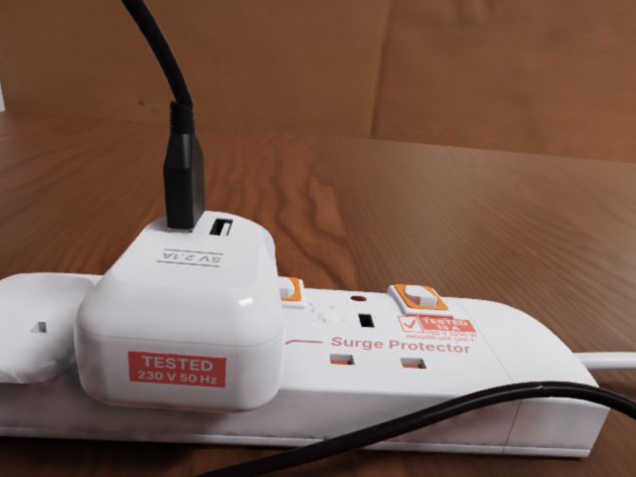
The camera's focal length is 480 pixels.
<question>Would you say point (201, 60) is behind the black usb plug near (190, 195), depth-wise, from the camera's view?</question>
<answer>yes</answer>
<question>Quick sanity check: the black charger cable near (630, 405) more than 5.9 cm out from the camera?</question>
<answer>yes</answer>
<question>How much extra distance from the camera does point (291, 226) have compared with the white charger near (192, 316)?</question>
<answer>I'd say 19.4 cm.</answer>
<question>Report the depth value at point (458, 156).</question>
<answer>About 53.6 cm.</answer>
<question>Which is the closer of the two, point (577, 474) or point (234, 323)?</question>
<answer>Point (234, 323) is the nearer one.</answer>
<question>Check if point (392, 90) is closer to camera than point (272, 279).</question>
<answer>no</answer>
